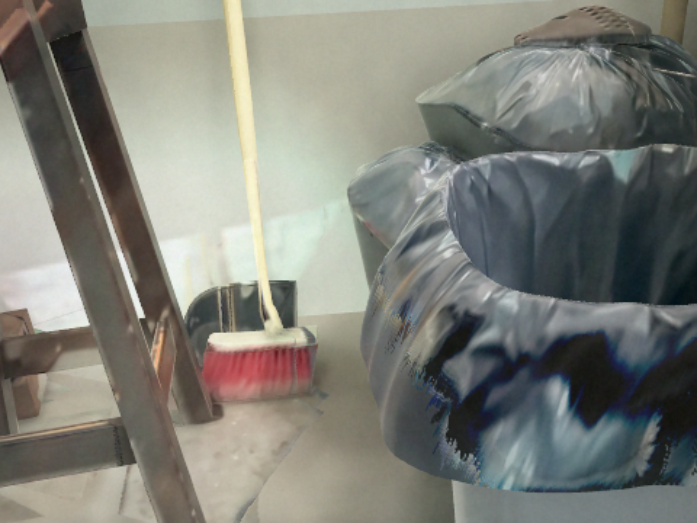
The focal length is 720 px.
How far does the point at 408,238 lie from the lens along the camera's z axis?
0.749 metres

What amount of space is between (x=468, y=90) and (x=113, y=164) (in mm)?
524

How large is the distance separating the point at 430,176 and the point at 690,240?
0.368 meters

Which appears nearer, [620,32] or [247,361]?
[620,32]

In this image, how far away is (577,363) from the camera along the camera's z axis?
1.818ft

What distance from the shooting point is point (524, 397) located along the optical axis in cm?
56.4

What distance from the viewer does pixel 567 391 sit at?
1.840 ft

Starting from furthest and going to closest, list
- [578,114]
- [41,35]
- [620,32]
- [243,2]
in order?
[243,2] → [620,32] → [578,114] → [41,35]

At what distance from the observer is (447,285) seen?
24.55 inches

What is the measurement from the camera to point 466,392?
57.6cm

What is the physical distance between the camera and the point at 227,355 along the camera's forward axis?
1.355 meters

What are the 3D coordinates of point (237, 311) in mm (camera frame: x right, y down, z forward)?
(-231, 105, 1522)

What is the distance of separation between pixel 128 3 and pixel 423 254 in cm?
90.6

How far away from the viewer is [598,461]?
568 millimetres

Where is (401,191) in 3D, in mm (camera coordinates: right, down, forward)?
(78, -103, 1049)

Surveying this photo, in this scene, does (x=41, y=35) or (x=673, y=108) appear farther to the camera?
(x=673, y=108)

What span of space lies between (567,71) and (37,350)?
934mm
